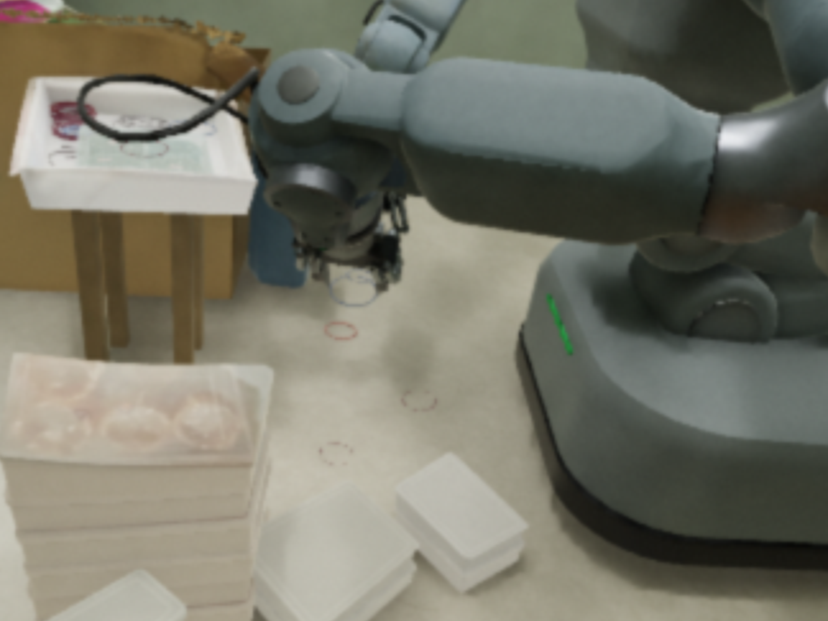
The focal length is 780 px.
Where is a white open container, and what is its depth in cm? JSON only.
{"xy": [90, 190], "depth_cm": 84.1}
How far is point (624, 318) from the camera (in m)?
1.037
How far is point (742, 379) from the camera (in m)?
0.950
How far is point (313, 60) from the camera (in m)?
0.474
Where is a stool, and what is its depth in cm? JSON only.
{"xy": [83, 223], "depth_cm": 94.0}
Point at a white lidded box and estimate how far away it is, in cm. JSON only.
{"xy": [341, 563], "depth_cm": 85.4}
